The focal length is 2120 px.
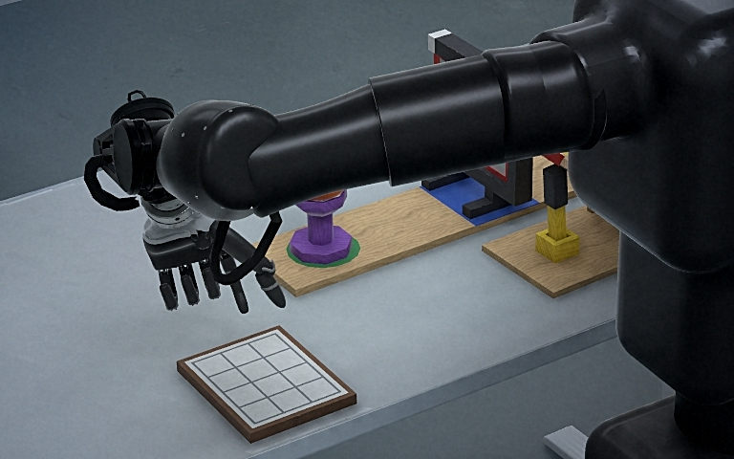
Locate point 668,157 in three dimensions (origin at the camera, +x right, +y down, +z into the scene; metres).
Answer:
(0.245, -0.059, 1.723)

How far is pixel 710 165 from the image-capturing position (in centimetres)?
171.3

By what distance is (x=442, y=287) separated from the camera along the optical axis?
7.438 feet

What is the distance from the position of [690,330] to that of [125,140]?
0.518m

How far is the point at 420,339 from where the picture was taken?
217.9 centimetres

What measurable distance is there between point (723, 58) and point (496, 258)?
67.3cm

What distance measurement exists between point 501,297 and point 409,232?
6.10 inches

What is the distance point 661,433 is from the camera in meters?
2.002

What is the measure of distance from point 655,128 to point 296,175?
296mm

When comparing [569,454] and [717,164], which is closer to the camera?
[717,164]

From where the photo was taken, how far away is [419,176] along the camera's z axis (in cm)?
170.4

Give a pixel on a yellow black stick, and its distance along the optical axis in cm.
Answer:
(556, 229), 228.3 cm

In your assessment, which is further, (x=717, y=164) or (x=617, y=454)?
(x=617, y=454)

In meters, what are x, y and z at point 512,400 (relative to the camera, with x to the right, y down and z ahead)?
(0.225, 0.263, 3.276)

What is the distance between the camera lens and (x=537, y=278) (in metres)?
2.262

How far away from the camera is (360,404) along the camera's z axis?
208.1 centimetres

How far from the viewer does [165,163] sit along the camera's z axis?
1.715 m

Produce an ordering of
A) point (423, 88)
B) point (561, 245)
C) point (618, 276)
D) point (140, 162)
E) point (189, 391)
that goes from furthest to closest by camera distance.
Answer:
point (561, 245)
point (189, 391)
point (618, 276)
point (140, 162)
point (423, 88)

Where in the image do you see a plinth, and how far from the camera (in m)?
(331, 239), 2.306 m

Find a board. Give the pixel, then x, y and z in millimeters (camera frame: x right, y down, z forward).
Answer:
(259,388), at (-106, 156, 2085)
